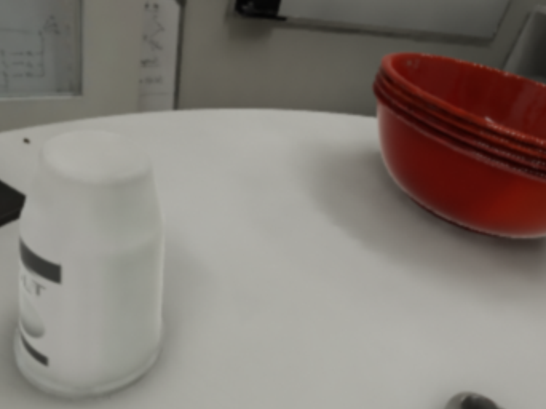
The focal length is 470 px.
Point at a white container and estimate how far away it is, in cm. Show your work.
Location: (77, 337)
Edges: (89, 131), (89, 399)
Size in the image = 399 - 131 = 268 px
Actual size: about 7.8 cm
Distance from the camera = focal length * actual size / size in the image = 470 * 7.8 / 268 = 13.7 cm
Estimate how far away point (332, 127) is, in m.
0.38
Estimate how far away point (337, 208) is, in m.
0.27
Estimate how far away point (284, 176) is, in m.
0.29
